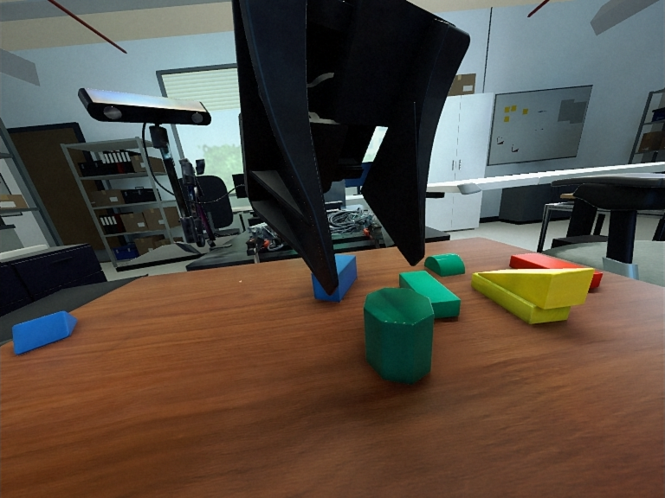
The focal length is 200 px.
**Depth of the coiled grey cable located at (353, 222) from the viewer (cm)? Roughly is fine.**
52 cm.

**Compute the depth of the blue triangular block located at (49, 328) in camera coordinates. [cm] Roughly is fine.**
18 cm.

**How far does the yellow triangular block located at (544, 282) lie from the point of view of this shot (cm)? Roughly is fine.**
13 cm.

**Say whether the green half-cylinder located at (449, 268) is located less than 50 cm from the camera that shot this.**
Yes.

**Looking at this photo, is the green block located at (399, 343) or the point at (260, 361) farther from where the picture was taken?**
The point at (260, 361).

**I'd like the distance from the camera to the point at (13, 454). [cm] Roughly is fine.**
10 cm.

